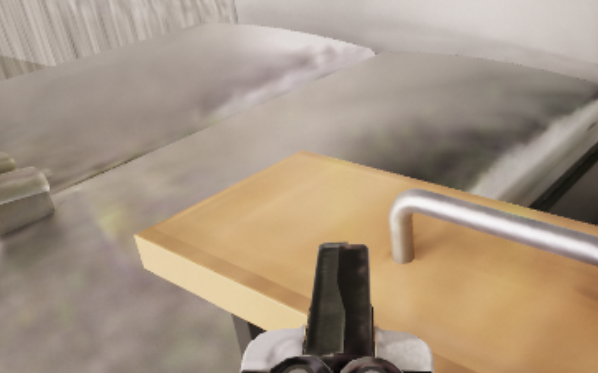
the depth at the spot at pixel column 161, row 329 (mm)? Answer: 471 mm
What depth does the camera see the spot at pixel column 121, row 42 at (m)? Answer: 1.868 m
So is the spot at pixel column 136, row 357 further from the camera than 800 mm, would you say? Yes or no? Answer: no
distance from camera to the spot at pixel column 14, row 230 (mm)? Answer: 644 mm
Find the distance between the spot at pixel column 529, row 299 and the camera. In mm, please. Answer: 222 mm
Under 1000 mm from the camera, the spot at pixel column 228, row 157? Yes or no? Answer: yes
